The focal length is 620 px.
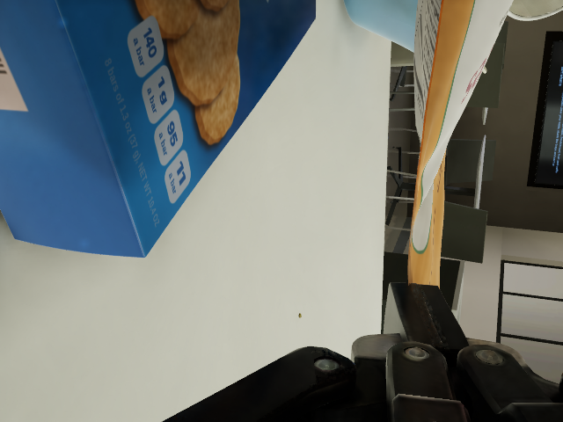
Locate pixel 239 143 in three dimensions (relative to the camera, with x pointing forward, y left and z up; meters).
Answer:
(0.287, 0.019, 0.031)

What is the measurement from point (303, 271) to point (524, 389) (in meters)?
0.295

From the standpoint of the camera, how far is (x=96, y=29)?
118 mm

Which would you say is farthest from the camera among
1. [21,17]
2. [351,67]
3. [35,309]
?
[351,67]

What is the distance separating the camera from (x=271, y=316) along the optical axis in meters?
0.354

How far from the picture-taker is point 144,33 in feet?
0.434

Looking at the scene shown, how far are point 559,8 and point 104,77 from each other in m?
0.382

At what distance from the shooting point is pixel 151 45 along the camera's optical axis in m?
0.135

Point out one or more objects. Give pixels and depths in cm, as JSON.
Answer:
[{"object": "orange packet", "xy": [451, 34], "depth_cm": 11.5}]

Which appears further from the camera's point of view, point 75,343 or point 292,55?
point 292,55

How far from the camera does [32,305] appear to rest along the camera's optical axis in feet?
0.549

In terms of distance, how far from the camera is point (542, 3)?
418 mm

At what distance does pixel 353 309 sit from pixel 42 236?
0.442m

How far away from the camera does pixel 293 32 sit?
22.2 centimetres

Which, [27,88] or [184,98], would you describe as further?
[184,98]

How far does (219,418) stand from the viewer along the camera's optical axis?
99 millimetres

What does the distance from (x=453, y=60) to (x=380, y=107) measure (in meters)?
0.477

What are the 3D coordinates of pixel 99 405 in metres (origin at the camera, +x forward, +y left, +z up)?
(0.202, 0.059, -0.063)
